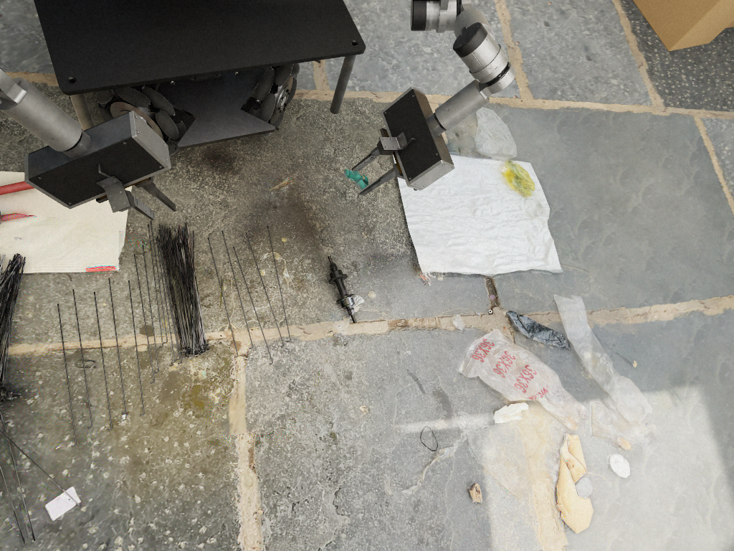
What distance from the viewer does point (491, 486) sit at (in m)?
1.05

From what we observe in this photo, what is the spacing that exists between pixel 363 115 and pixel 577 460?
3.035 ft

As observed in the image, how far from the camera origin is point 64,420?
2.980 feet

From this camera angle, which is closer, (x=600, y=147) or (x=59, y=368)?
(x=59, y=368)

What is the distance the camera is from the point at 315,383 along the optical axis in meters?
1.04

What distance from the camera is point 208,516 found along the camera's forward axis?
90.8 cm

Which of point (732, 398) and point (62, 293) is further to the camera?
point (732, 398)

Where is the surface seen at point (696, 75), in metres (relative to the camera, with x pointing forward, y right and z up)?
(1.724, 1.071, 0.649)

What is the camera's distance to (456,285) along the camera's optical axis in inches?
47.37

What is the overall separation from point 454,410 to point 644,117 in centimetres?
110.7

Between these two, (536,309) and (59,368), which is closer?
(59,368)

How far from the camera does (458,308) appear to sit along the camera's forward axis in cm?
118.2

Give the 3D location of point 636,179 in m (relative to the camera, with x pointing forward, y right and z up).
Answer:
(1.476, 0.749, 0.268)

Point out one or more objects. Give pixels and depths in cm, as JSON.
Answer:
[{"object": "clear plastic bag", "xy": [620, 394], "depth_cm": 117.0}, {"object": "translucent plastic scrap", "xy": [502, 148], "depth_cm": 136.2}, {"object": "white woven sack sheet", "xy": [482, 222], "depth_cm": 127.7}, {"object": "black plastic bag", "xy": [521, 321], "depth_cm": 120.3}, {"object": "black hub", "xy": [342, 289], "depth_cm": 109.6}, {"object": "tan paper wrapping", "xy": [570, 501], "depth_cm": 106.3}]

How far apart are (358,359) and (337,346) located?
0.157ft

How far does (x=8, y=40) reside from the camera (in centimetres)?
115.0

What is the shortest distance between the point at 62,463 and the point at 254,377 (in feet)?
1.12

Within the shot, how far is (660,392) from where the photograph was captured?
123.4 centimetres
